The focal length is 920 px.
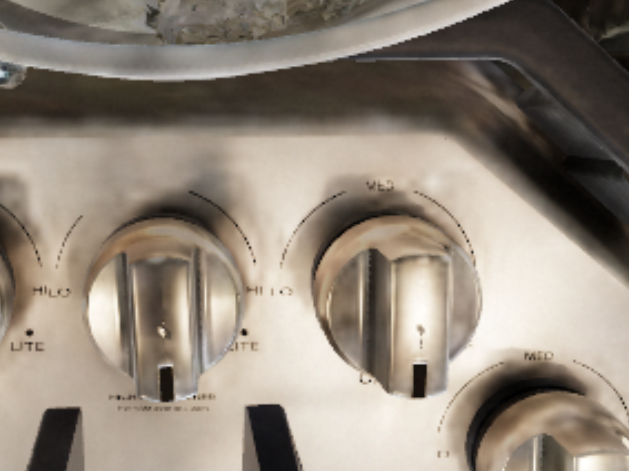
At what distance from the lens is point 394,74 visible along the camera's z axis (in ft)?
0.900

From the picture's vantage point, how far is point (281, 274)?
0.261 meters

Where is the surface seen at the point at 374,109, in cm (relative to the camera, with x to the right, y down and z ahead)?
(1.6, -3.5, 25.9)

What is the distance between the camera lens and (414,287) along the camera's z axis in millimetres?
225

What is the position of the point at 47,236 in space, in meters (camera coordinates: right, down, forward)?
(-0.074, 0.000, 0.249)

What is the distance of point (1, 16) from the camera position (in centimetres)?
18.7

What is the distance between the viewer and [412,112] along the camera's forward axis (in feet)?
0.854

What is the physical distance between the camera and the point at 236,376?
10.49 inches

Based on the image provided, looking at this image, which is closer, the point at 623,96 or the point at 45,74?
the point at 623,96

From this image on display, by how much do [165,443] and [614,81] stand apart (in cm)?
15.5

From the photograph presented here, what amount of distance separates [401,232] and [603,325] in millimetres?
76

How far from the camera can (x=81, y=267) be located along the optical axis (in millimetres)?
252

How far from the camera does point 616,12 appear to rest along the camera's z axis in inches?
9.58

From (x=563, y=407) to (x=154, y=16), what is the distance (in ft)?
0.488

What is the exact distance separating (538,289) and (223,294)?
0.307 ft
